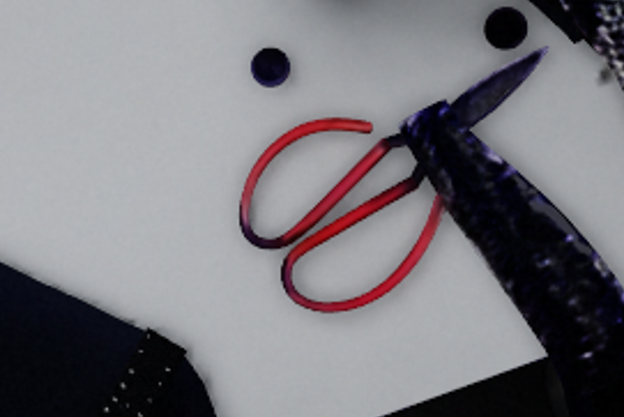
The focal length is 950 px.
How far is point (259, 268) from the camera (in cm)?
50.7
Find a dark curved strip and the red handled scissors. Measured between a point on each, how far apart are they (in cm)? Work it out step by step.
Dark curved strip: pixel (551, 296), depth ~ 49.0 cm
Red handled scissors: pixel (302, 247), depth ~ 49.8 cm
Difference across the image ~ 13.0 cm
Depth difference = 49.8 - 49.0 = 0.8 cm
Total distance = sqrt(difference across the image**2 + depth difference**2) = sqrt(13.0**2 + 0.8**2) = 13.0 cm
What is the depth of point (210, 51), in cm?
51.2
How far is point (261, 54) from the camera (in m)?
0.51
